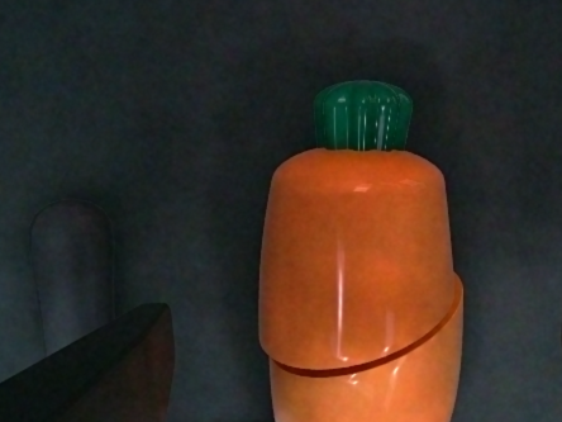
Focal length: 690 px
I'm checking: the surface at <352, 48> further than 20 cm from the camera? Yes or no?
no
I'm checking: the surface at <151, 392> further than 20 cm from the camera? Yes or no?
no
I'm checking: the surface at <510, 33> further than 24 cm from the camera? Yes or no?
no
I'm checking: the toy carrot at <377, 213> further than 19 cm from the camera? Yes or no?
no
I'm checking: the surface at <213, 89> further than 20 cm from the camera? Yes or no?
no
